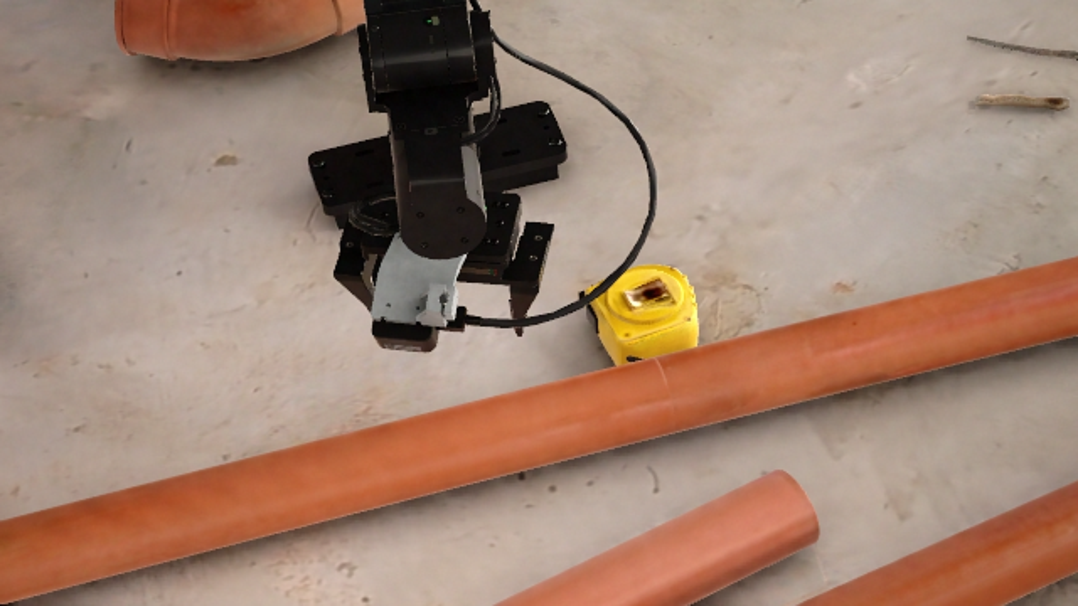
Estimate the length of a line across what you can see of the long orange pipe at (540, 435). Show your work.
True span ≈ 5.6 cm
Edges: (528, 387), (547, 464)
Span in pixels = √((547 - 528)² + (464 - 387)²) = 79 px
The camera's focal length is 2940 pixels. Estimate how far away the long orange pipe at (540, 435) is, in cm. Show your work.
Distance = focal length · true span / span in pixels = 2940 · 5.6 / 79 = 208.4 cm
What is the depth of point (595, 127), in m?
2.380
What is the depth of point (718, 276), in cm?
224.2
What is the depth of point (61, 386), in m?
2.208
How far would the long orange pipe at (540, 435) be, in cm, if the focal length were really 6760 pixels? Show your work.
Distance = focal length · true span / span in pixels = 6760 · 5.6 / 79 = 479.2 cm
